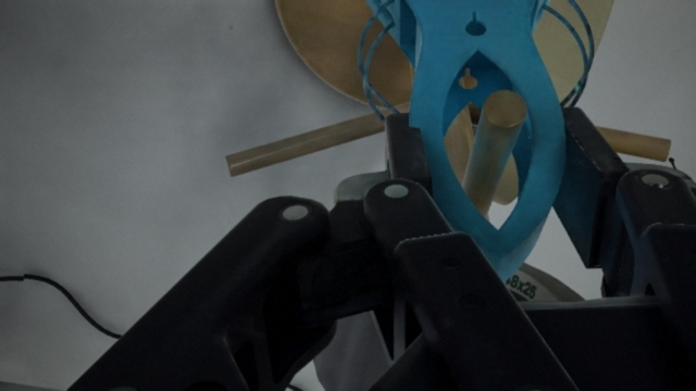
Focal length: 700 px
Prompt: Find out if the black cable at (x=81, y=311) is farther than 100 centimetres from the camera
True or false?
Response: False.

Prompt: Find out if pixel (x=224, y=335) is farther than 5 centimetres from the camera
True or false?
Response: True.

Prompt: Find out if pixel (x=230, y=150) is farther than 30 centimetres from the camera
True or false?
Response: True.

